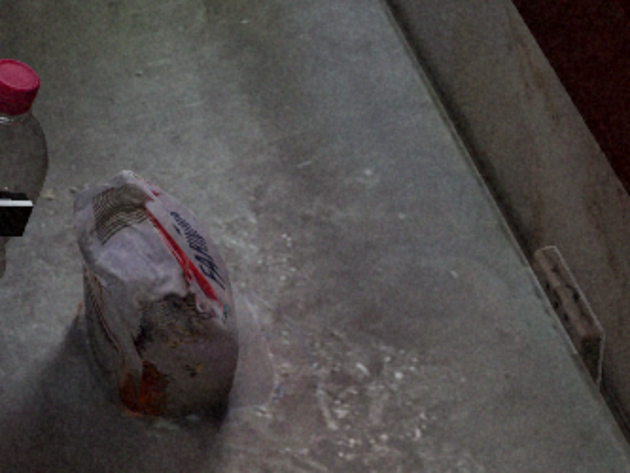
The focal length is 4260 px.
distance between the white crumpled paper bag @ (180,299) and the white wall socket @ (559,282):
0.9 feet
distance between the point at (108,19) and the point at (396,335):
1.1 feet
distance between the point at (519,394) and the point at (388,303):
0.3 feet
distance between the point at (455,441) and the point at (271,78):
1.1 feet
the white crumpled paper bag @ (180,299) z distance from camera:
7.8 feet
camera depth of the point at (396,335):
8.2 feet
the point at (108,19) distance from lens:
8.9 feet
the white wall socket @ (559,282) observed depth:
8.3 feet
